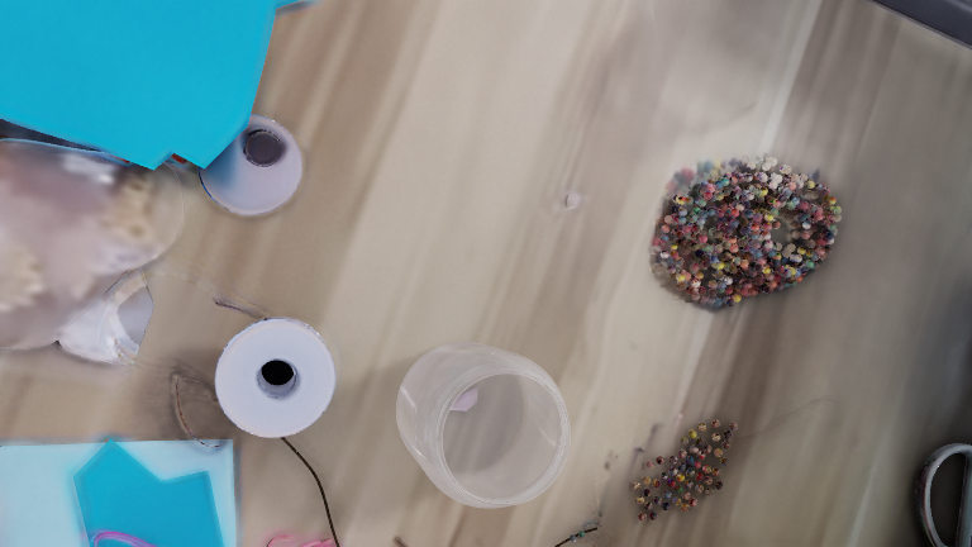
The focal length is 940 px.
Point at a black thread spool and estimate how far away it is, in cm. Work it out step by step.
Position in the image: (291, 362)
Edges: (220, 405), (329, 350)
Apparent size = √((329 − 220)² + (405 − 350)²) = 122 px
Real size ≈ 6.0 cm
Distance from the camera = focal length × real size / apparent size = 940 × 6.0 / 122 = 46.2 cm
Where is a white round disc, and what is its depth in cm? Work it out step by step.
Position in the image: (265, 186)
Edges: (220, 205), (292, 135)
Apparent size = √((292 − 220)² + (205 − 135)²) = 100 px
Real size ≈ 5.7 cm
Distance from the camera = focal length × real size / apparent size = 940 × 5.7 / 100 = 53.6 cm
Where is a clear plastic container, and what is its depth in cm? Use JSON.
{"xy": [513, 404], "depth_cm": 56.1}
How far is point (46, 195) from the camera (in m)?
0.508
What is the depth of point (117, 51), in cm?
50.4
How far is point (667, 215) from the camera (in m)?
0.578
